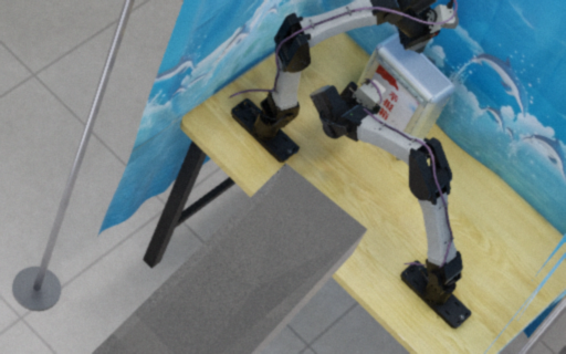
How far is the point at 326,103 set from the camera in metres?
4.31

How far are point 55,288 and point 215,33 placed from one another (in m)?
1.12

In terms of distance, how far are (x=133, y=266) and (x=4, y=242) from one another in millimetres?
380

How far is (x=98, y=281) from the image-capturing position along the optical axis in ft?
16.56

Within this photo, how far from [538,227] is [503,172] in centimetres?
17.6

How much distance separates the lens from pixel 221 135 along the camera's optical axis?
4524mm

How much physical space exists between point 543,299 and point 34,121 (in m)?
1.70

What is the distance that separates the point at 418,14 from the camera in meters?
4.31

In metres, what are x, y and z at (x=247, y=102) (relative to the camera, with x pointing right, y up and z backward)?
(-0.094, 0.195, -4.529)

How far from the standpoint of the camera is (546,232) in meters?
4.64

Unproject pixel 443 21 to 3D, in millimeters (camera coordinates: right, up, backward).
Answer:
(387, 374, -4174)

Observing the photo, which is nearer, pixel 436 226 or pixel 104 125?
pixel 436 226

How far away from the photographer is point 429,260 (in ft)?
14.15

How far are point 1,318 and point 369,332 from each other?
1100 millimetres

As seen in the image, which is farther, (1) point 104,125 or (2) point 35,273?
(1) point 104,125

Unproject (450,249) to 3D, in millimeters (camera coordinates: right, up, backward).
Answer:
(414, -179, -4288)

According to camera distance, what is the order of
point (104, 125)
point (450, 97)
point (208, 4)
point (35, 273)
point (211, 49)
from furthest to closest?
point (104, 125) → point (35, 273) → point (450, 97) → point (211, 49) → point (208, 4)

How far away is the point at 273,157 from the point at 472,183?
1.820ft

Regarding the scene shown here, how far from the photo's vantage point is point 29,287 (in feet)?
16.28

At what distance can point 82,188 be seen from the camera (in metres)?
5.20

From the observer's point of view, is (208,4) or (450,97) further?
(450,97)

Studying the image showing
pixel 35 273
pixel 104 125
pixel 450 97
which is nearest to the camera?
pixel 450 97

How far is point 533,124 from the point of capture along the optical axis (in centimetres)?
445.5
